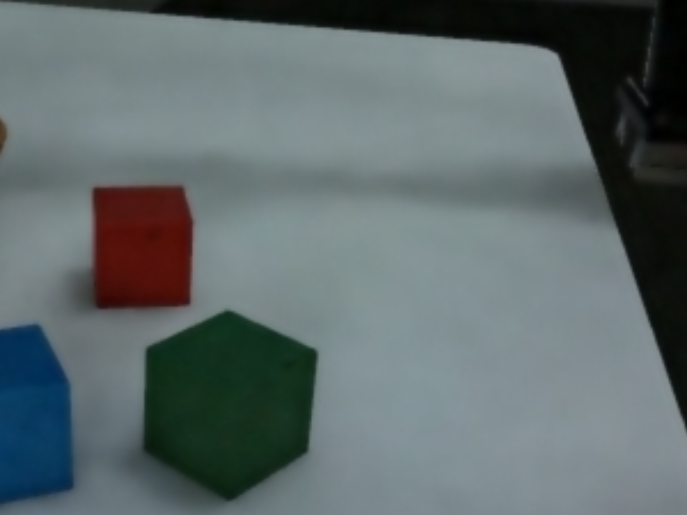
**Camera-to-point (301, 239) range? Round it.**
I'd estimate 67 cm.

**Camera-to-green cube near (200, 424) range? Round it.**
I'd estimate 42 cm.

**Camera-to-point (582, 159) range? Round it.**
I'd estimate 85 cm.

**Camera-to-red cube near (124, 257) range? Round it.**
I'd estimate 55 cm.

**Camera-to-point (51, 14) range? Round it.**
I'd estimate 116 cm.

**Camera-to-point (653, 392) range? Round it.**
I'd estimate 54 cm.

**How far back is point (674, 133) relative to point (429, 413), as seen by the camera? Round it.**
Point (674, 133) sits 21 cm further back.

